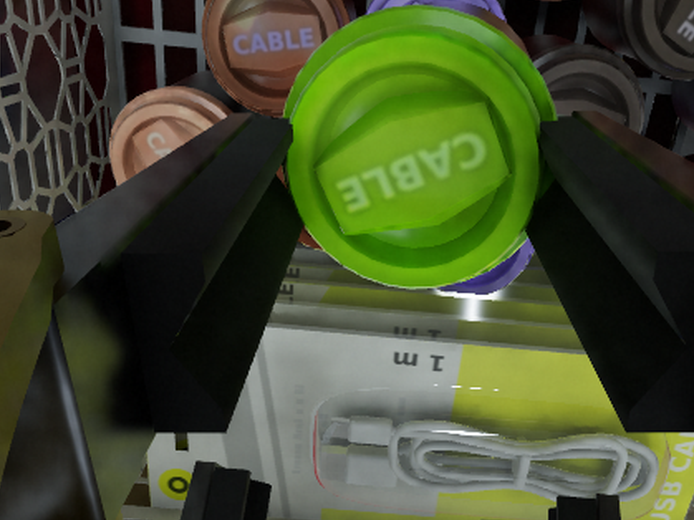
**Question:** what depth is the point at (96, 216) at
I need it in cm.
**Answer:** Looks like 7.3 cm.

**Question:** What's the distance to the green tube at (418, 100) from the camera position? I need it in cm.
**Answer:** Somewhere near 11.9 cm.

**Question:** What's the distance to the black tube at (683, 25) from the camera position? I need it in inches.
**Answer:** 8.8 in.

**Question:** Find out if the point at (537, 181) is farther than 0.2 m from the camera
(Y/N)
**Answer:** N

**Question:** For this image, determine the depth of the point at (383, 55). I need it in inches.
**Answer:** Approximately 4.5 in.

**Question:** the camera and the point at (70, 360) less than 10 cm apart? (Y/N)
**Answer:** Y

